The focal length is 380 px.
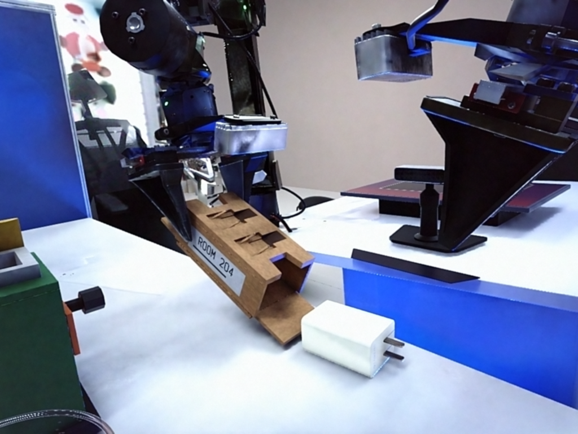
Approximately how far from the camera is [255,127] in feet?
1.074

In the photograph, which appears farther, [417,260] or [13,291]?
[417,260]

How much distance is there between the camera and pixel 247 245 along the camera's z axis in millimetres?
361

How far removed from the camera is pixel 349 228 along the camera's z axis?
0.701 meters

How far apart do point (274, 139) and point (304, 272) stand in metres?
0.133

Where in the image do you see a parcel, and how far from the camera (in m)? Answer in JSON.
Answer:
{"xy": [228, 244], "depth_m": 0.348}

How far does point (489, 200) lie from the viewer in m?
0.188

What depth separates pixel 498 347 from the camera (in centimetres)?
62.0

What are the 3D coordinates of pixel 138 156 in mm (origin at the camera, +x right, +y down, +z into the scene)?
(-135, -55, 342)

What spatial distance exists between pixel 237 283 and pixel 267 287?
0.148 ft

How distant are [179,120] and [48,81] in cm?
60.5

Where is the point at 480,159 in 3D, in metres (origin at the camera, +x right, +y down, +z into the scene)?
(0.093, -0.028, 0.184)

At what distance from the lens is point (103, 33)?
12.25 inches

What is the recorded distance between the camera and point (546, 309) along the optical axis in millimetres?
560

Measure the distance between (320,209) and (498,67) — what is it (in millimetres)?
663

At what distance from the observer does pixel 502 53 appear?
0.185m

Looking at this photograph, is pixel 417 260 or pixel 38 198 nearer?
pixel 417 260

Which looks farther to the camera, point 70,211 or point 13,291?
point 70,211
